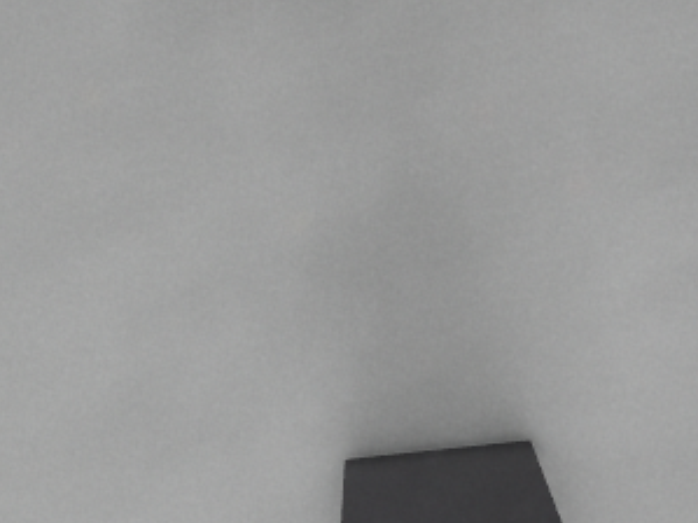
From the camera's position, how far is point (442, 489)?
130.5 cm

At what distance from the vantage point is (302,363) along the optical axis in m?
1.417

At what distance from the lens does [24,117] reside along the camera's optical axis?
139.5cm

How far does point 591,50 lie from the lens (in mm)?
1384

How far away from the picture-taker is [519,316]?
4.627 ft

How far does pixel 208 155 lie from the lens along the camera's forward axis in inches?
55.01

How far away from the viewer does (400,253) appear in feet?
4.611

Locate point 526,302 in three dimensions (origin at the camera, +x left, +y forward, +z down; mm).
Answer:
(-132, 1409, 30)

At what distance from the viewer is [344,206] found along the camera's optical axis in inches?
55.17

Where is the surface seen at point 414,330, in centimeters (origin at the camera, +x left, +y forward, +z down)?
(-4.9, 141.3, 5.1)

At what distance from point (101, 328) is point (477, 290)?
11.25 inches

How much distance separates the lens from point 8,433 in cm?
142.7

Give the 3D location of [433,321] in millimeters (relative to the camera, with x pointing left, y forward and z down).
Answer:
(-63, 1412, 44)
